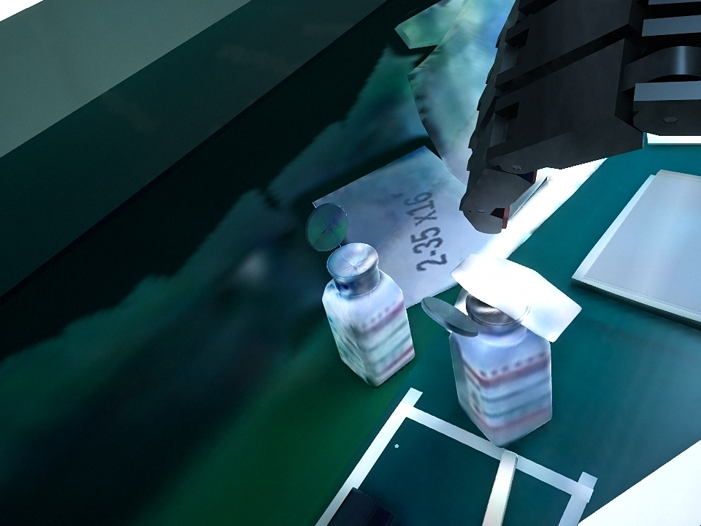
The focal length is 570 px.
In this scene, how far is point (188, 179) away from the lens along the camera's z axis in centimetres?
81.3

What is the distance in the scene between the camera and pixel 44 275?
2.332 feet

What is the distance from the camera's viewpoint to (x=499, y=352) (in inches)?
14.19

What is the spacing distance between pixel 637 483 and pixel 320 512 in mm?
209

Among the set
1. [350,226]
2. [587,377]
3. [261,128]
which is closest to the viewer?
[587,377]

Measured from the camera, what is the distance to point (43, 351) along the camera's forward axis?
0.604 meters

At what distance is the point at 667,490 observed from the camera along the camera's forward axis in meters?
0.370

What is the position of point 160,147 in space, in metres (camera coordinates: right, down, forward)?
(-0.299, -0.182, 0.885)

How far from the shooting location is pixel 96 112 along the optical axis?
1.048 meters

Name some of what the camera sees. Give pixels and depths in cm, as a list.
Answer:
- white wipe (497, 290): 35.5 cm
- white stick (497, 516): 37.7 cm
- striped bottle (485, 351): 36.4 cm

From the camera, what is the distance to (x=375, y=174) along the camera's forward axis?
72.0cm

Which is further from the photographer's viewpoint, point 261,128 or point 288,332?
point 261,128

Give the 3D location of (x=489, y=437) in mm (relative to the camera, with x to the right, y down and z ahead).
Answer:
(99, 125, 416)

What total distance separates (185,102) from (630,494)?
887mm

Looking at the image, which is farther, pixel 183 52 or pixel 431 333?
pixel 183 52

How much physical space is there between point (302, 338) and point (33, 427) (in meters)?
0.268

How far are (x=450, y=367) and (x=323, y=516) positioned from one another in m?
0.155

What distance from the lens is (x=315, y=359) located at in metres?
0.523
